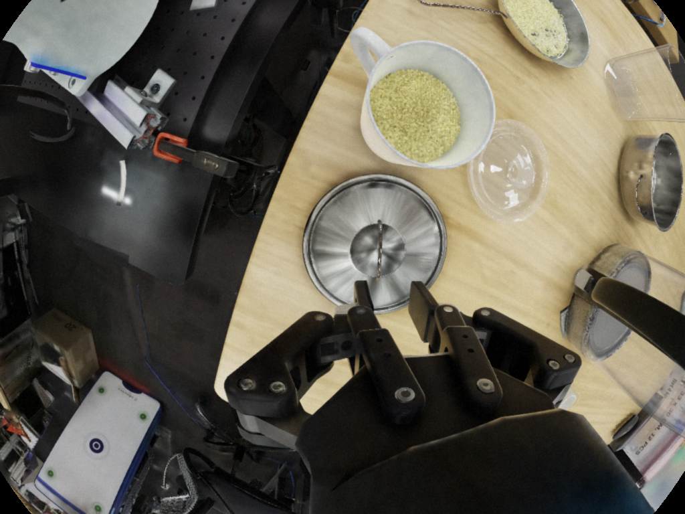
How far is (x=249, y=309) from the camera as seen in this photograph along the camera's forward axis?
0.247m

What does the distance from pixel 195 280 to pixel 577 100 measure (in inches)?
48.49

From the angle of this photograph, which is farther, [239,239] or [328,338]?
[239,239]

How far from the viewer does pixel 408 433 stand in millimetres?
62

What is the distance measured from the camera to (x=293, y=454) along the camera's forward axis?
140.2 centimetres

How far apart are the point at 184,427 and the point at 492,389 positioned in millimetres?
1965

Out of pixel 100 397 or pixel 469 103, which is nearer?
pixel 469 103

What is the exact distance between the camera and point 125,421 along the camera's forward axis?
104.2cm

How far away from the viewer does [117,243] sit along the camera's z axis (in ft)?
0.958

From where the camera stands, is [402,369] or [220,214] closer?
[402,369]

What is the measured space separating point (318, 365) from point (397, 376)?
0.054 metres

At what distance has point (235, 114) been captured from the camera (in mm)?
257

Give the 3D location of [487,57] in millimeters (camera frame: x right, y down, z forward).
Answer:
(128, -176, 179)

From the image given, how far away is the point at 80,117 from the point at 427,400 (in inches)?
18.58

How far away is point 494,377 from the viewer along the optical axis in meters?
0.072

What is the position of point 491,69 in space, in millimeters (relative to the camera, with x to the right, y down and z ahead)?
(132, -166, 182)

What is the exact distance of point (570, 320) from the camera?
0.252m
